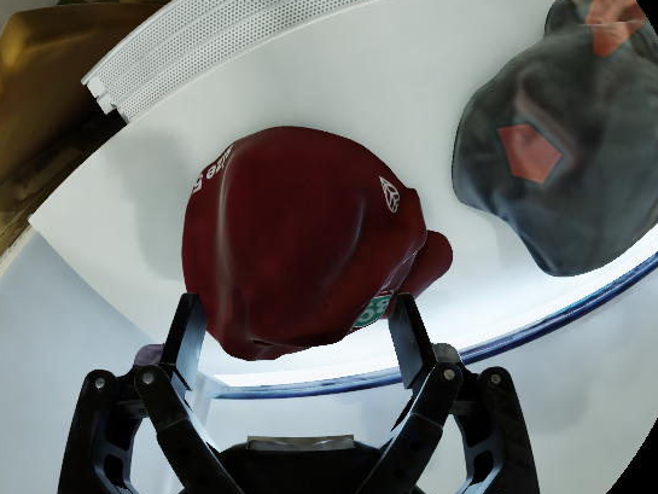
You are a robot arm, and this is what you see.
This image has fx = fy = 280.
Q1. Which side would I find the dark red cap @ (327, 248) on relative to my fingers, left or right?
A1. My answer: right.

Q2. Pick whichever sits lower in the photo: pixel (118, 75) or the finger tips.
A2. The finger tips are lower in the photo.

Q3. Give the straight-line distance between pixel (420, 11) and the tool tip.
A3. 17.7 centimetres, roughly.

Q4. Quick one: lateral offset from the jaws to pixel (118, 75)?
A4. Something like 24.3 centimetres left.

